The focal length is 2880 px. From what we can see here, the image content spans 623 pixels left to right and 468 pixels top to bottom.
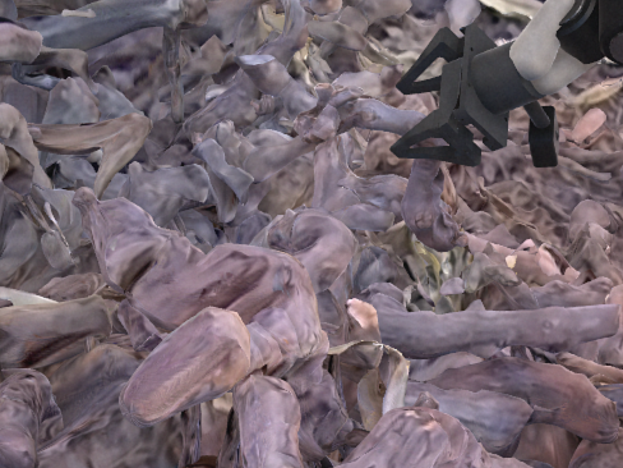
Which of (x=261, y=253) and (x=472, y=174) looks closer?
(x=261, y=253)

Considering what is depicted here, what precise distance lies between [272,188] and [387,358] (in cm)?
22.6

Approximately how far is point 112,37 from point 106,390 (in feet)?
2.131

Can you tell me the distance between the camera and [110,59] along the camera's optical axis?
9.950 ft

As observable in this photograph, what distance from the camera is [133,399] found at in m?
2.044

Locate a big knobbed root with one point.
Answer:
[235, 334]

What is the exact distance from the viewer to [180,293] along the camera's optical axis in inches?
89.05

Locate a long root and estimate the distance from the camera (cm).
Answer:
[535, 325], 251.6 cm

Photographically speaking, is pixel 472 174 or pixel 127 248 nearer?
pixel 127 248

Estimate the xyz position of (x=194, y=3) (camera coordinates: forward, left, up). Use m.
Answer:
(2.914, 0.118, 0.233)

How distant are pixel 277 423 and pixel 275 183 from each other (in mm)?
676

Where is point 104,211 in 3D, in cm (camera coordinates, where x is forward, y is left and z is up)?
(227.8, 16.4, 1.8)

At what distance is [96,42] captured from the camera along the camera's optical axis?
292.2 cm

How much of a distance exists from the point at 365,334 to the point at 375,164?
1.393 feet

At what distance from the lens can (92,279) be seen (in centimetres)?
248.6

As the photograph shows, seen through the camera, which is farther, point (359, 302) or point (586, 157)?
point (586, 157)

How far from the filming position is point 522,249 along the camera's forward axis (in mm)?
2898

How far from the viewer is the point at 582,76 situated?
3.243 m

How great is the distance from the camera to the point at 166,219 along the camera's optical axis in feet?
8.655
